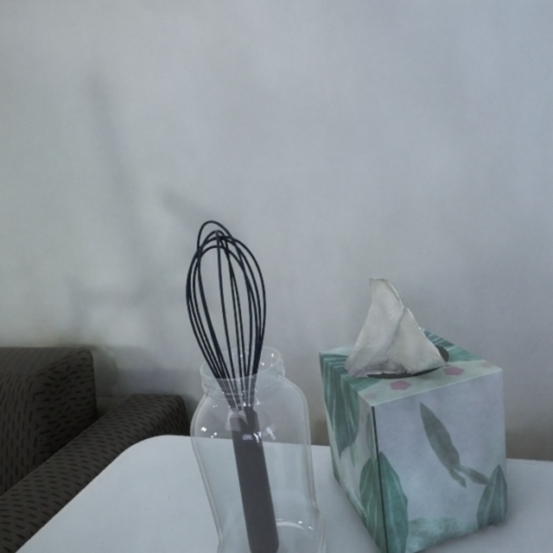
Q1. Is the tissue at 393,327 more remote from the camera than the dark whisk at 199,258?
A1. yes

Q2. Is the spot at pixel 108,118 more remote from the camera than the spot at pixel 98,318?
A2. no

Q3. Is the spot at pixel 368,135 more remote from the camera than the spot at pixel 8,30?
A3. no

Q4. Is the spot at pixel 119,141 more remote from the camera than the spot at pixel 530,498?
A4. yes

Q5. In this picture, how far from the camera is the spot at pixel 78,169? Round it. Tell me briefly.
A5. The camera is 0.79 m from the spot at pixel 78,169.

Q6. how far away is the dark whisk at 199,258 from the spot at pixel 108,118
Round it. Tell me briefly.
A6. It comes to 0.56 m.

